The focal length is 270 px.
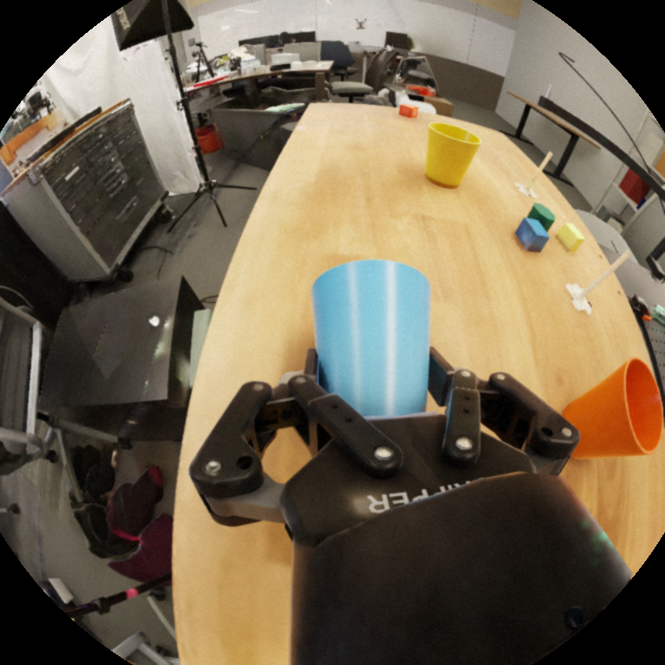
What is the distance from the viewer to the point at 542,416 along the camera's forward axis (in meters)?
0.080

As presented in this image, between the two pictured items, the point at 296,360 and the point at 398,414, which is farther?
the point at 296,360

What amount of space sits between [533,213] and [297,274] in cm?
33.3

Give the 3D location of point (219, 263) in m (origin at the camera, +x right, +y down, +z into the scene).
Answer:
(-0.578, -0.352, 1.254)

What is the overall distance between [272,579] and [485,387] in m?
0.184

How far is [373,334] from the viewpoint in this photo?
4.96 inches

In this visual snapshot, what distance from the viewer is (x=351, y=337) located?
129mm

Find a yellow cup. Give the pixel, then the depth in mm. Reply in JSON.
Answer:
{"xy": [456, 159], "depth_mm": 279}

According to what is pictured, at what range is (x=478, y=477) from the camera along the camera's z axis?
0.062 meters

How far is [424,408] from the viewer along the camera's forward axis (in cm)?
12.9

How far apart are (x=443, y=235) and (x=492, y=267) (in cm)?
6.7

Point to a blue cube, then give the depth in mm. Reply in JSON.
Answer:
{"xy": [528, 229], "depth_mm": 259}

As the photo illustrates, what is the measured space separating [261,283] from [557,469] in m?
0.250

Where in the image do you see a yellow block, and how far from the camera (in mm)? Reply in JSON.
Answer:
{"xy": [571, 244], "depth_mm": 271}

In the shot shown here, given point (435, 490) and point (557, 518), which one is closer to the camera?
point (557, 518)

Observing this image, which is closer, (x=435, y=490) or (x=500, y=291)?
(x=435, y=490)

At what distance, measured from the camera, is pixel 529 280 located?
0.249 m

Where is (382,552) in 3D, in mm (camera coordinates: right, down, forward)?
(7, 33, 30)

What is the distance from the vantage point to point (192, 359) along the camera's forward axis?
56.6 centimetres

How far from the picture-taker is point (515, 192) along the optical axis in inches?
13.72

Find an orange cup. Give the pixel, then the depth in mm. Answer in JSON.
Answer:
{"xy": [610, 411], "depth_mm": 109}

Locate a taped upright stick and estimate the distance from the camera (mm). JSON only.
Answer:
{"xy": [576, 294], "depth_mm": 238}
